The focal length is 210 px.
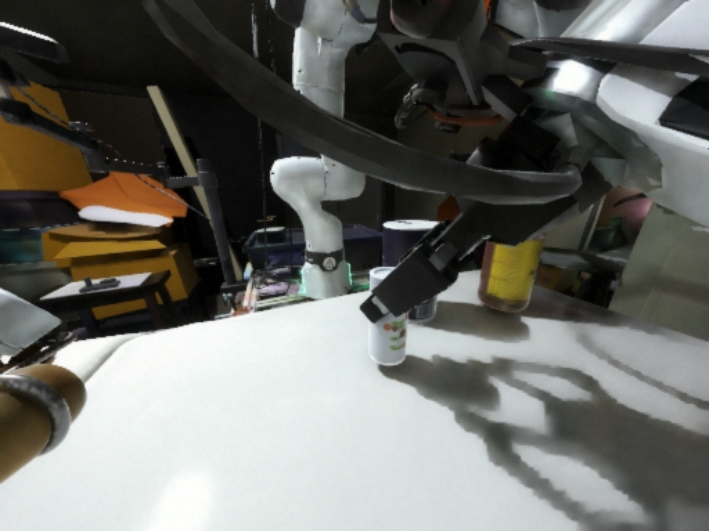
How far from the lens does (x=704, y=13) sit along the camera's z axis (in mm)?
66

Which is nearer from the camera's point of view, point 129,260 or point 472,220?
point 472,220

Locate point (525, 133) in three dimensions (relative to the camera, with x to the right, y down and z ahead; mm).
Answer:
(86, -67, 107)

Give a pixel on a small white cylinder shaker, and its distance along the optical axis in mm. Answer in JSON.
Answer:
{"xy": [393, 339], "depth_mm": 207}

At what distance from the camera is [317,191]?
21.52 inches

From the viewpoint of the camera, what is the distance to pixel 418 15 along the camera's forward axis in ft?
0.251

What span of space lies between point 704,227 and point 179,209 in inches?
108.67

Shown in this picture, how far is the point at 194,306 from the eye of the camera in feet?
5.362

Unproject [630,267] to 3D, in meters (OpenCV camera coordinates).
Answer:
(1.367, 0.010, 1.057)

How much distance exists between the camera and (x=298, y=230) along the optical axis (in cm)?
117.4

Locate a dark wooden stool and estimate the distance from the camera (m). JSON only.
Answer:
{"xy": [81, 300], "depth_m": 0.955}

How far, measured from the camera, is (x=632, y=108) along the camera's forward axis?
2.98 inches

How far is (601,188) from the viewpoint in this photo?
0.351 feet

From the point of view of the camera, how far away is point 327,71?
0.422 metres

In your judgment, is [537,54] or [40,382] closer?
[40,382]

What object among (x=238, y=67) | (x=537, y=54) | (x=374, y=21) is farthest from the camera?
(x=374, y=21)

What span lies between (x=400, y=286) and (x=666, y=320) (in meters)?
1.644

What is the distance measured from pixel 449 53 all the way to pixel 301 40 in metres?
0.484

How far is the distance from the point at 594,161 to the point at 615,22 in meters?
0.049
